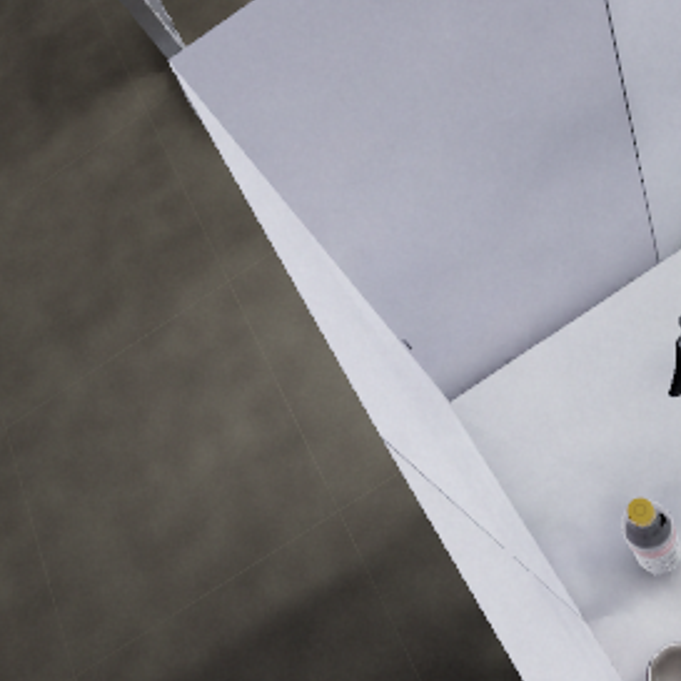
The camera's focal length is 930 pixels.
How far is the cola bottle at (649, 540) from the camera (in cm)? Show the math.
Physical span ≈ 5.6 cm
Opposite edges: (631, 547), (675, 531)
Span in pixels = √((675 - 631)² + (547 - 531)²) = 47 px
Distance = focal length · physical span / span in pixels = 930 · 5.6 / 47 = 110.8 cm
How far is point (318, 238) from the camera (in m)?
1.044
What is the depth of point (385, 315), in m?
1.224
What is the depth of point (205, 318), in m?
2.660
